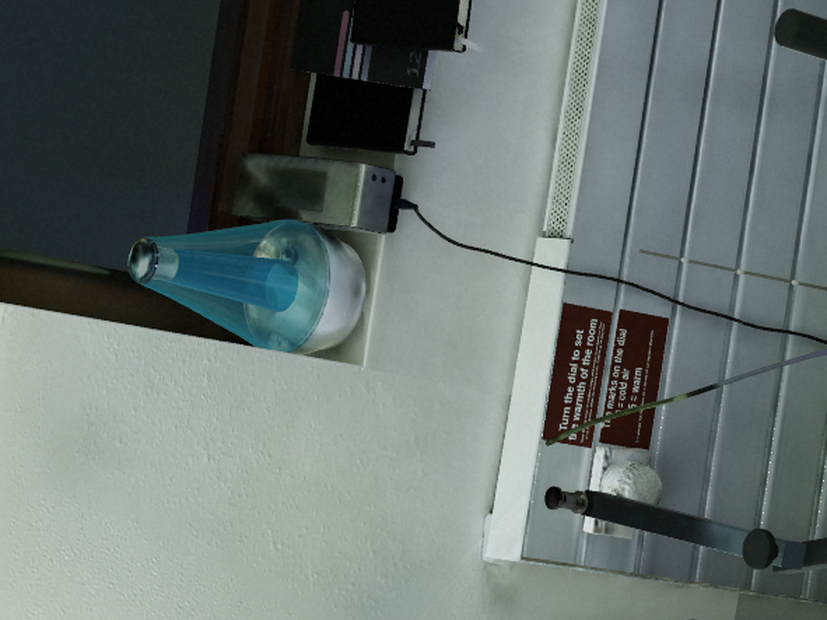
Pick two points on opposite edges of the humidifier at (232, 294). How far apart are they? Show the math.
Real size ≈ 10.0 cm
Opposite edges: (224, 228), (238, 335)
Apparent size = √((238 - 224)² + (335 - 228)²) = 108 px
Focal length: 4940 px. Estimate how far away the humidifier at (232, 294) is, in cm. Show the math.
Depth = focal length × real size / apparent size = 4940 × 10.0 / 108 = 457.4 cm
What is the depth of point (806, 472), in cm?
473.8
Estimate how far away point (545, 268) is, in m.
4.510
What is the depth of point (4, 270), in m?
4.419
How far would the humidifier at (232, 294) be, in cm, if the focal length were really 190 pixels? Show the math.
Depth = focal length × real size / apparent size = 190 × 10.0 / 108 = 17.6 cm
